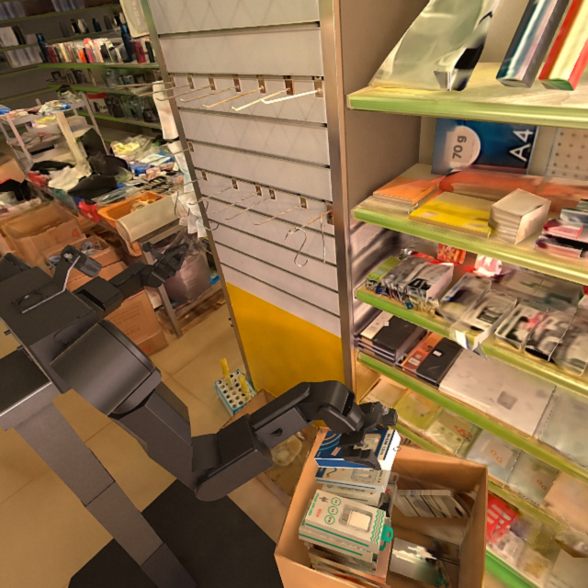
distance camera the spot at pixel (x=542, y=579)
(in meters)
1.324
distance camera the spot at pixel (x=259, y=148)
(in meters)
1.176
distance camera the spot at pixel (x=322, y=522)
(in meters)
0.939
